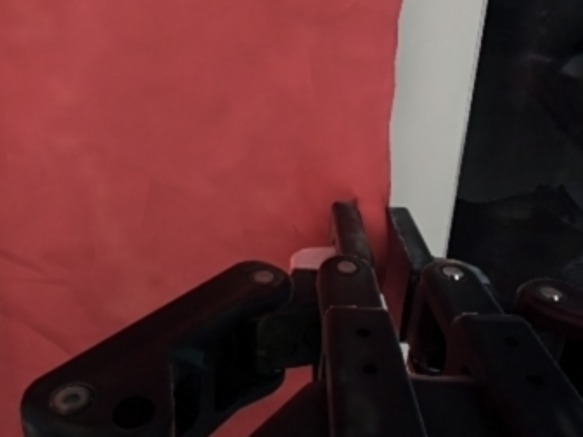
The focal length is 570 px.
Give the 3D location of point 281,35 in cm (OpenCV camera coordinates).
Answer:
(-0.4, -5.4, 16.5)

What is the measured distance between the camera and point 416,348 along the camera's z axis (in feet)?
0.435

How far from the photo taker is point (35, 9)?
169 mm

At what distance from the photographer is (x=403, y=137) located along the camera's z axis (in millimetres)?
220

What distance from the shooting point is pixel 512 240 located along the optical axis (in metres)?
0.864

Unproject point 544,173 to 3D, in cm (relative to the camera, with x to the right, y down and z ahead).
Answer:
(25.9, -4.9, 62.2)

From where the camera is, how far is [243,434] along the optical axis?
225 mm

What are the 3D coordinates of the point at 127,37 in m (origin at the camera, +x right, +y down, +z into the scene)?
(-0.051, -0.056, 0.169)

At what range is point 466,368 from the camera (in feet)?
0.338

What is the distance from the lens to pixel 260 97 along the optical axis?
0.172 meters

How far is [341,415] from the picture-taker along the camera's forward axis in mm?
80

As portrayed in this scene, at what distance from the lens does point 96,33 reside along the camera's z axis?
0.557 ft
